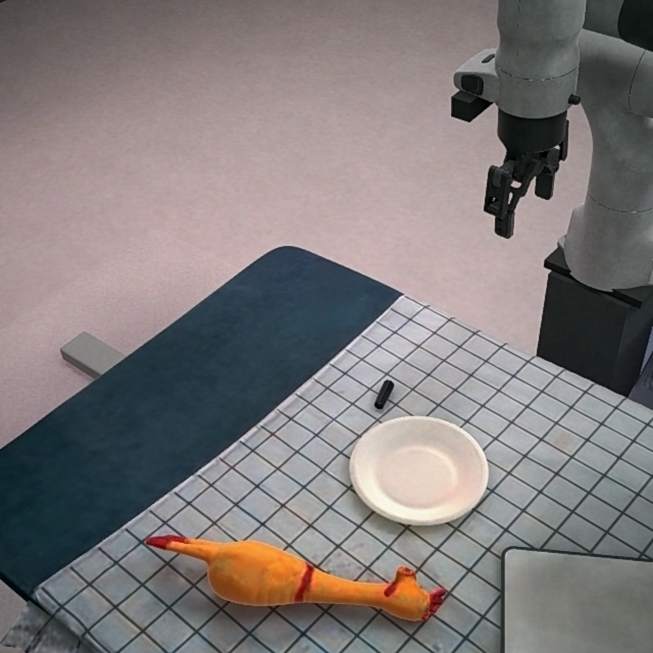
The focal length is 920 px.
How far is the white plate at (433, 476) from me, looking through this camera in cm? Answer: 118.3
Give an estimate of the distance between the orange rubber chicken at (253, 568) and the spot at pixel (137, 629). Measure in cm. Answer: 15.7
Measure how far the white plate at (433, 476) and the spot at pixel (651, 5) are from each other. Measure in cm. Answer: 61.2
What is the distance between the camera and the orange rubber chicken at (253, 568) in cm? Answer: 102.0
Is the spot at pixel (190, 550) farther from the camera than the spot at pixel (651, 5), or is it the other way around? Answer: spot at pixel (190, 550)
